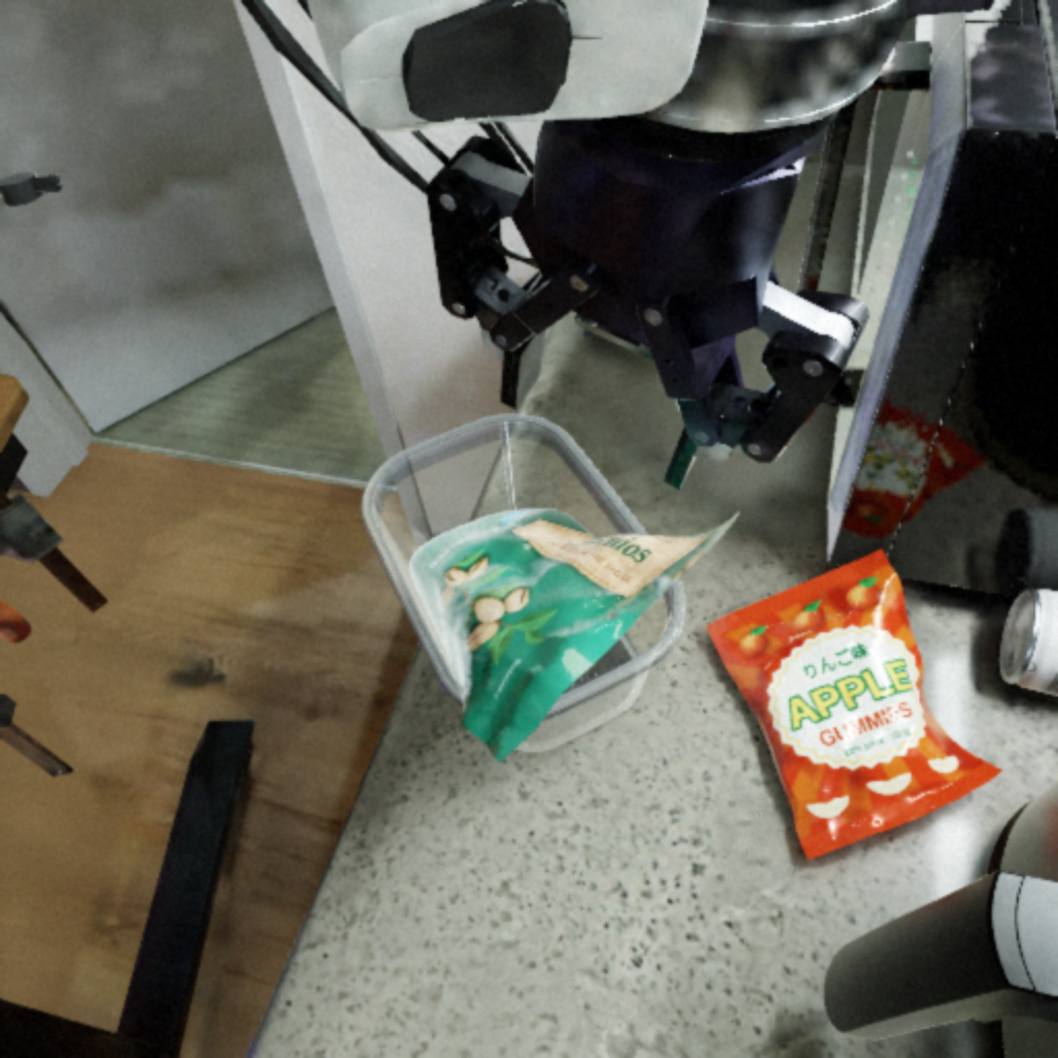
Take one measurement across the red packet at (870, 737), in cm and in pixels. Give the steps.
Physical span ≈ 13.1 cm
Opposite edges: (803, 582), (907, 822)
Span in pixels = √((907 - 803)² + (822 - 582)²) = 262 px
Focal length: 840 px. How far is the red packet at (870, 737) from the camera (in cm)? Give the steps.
Distance from the camera = focal length × physical span / span in pixels = 840 × 13.1 / 262 = 42.0 cm
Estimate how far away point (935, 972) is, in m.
0.271
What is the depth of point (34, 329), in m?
1.725
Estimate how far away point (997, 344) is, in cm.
35.1
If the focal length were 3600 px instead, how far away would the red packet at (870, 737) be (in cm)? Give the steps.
Distance from the camera = focal length × physical span / span in pixels = 3600 × 13.1 / 262 = 180.0 cm
